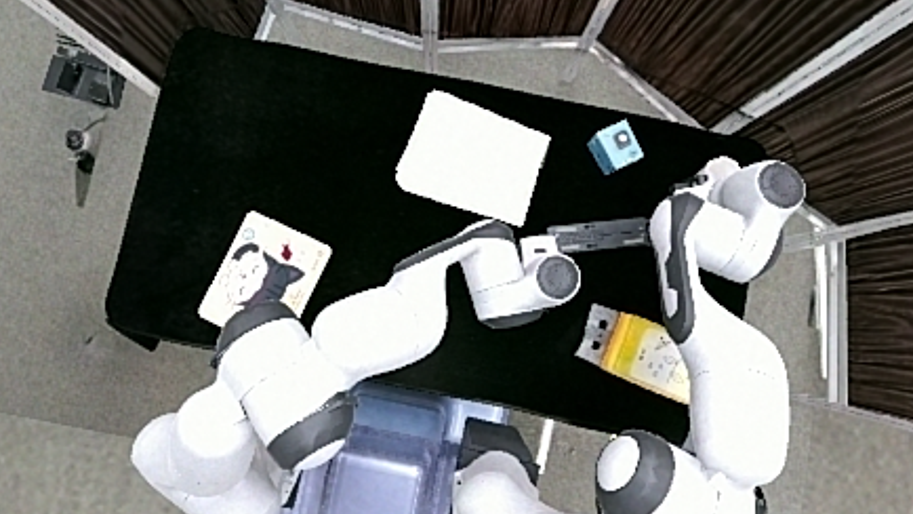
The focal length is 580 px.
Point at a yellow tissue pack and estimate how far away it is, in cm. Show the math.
Pixel: (627, 354)
Edges: (630, 380), (653, 322)
Size in the image = sqrt((653 - 630)**2 + (380 - 322)**2) = 62 px
Actual size ~ 13.0 cm
Distance = focal length * actual size / size in the image = 580 * 13.0 / 62 = 121.6 cm
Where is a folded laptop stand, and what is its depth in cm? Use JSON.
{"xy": [571, 243], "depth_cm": 128.8}
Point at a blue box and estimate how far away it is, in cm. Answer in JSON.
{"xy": [625, 148], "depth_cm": 124.9}
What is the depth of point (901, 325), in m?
1.485
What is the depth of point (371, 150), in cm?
131.5
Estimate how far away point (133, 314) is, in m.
1.279
